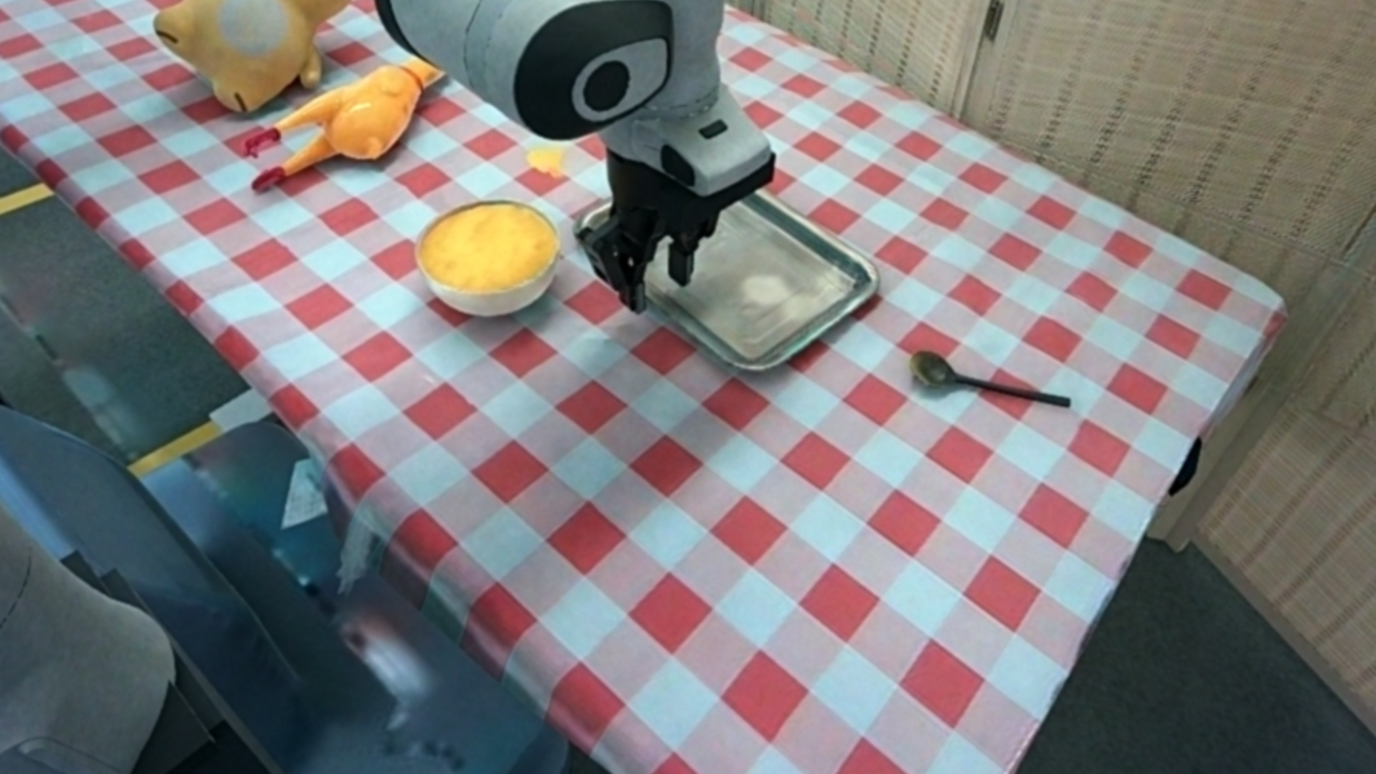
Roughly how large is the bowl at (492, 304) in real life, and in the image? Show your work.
Actual span ≈ 11.7 cm
Edge pixels: (415, 257), (559, 257)
Span in pixels = 559 − 415 = 144 px
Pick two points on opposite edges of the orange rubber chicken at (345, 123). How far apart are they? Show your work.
Actual span ≈ 6.7 cm
Edge pixels: (330, 91), (361, 158)
Span in pixels = √((361 − 330)² + (158 − 91)²) = 74 px
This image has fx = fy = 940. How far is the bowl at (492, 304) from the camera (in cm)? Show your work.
Distance from the camera = focal length × actual span ÷ span in pixels = 940 × 11.7 ÷ 144 = 76.4 cm
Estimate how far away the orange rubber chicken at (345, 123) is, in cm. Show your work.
Distance from the camera = focal length × actual span ÷ span in pixels = 940 × 6.7 ÷ 74 = 85.1 cm
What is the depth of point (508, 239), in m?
0.790
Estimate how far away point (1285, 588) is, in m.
1.372
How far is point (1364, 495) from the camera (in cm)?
121.5
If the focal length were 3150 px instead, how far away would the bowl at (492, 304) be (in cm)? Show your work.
Distance from the camera = focal length × actual span ÷ span in pixels = 3150 × 11.7 ÷ 144 = 255.9 cm
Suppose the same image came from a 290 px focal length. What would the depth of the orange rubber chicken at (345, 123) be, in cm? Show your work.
Distance from the camera = focal length × actual span ÷ span in pixels = 290 × 6.7 ÷ 74 = 26.3 cm
